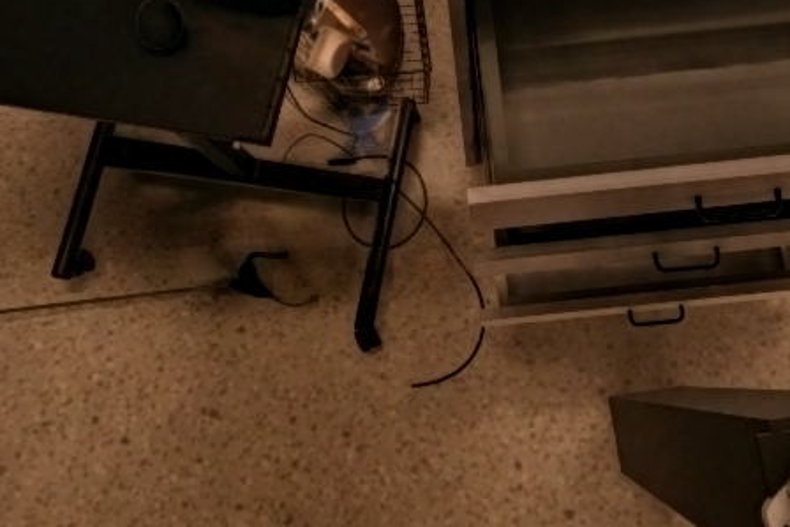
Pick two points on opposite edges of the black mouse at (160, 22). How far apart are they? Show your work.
Real size ≈ 5.6 cm
Endpoints: (136, 22), (182, 22)
Apparent size = 182 - 136 = 46 px
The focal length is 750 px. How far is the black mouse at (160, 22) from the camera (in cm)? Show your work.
Distance = focal length × real size / apparent size = 750 × 5.6 / 46 = 91.3 cm
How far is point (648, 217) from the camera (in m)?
1.123
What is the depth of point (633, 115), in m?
0.904
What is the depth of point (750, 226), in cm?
100.1
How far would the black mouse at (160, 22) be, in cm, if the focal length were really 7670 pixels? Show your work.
Distance = focal length × real size / apparent size = 7670 × 5.6 / 46 = 933.7 cm
